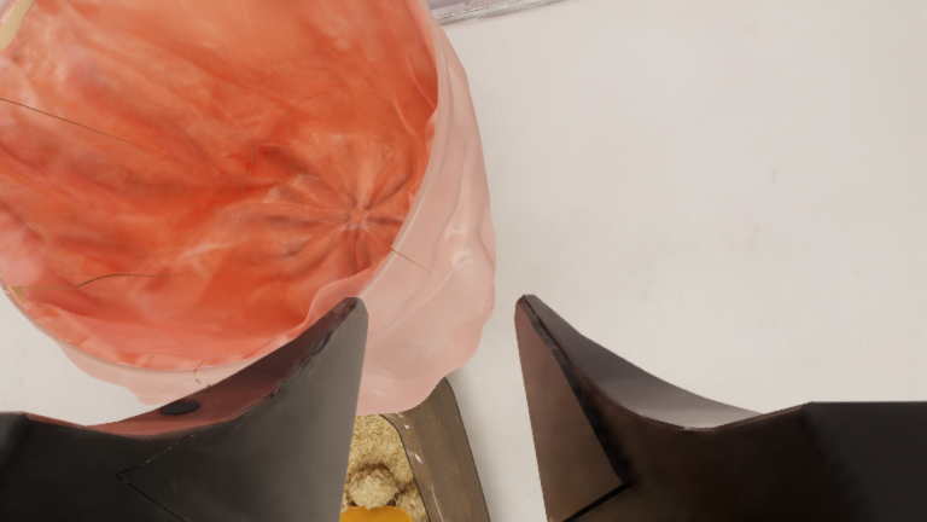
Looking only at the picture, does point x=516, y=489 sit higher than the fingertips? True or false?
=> false
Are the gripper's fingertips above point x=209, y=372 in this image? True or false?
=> true
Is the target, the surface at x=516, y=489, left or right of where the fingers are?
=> right
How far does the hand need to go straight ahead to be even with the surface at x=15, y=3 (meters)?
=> 0.17m
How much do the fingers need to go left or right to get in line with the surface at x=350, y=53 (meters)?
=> left: 0.07m
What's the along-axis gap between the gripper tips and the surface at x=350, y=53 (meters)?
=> 0.23m
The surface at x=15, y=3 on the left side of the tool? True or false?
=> true
